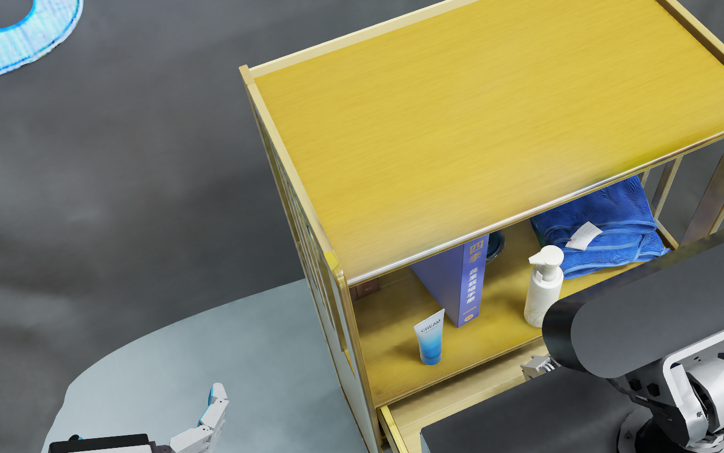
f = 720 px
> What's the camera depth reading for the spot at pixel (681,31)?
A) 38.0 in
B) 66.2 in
A) 38.0 in
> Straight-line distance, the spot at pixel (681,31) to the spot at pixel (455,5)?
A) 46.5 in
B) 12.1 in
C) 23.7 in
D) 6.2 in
B) 12.1 in
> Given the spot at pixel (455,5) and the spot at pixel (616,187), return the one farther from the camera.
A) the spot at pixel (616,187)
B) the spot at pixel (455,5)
A) the spot at pixel (616,187)
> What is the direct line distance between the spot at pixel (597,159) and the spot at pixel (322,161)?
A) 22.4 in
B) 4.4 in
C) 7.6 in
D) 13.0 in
D) 13.0 in
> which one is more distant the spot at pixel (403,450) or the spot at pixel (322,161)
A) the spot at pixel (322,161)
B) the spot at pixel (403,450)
B) the spot at pixel (403,450)
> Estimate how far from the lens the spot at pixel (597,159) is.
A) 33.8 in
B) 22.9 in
A) 33.8 in
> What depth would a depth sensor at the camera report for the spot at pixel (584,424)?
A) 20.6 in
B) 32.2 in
A) 20.6 in
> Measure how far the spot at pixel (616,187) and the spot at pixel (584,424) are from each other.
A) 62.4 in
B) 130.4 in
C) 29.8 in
C) 29.8 in
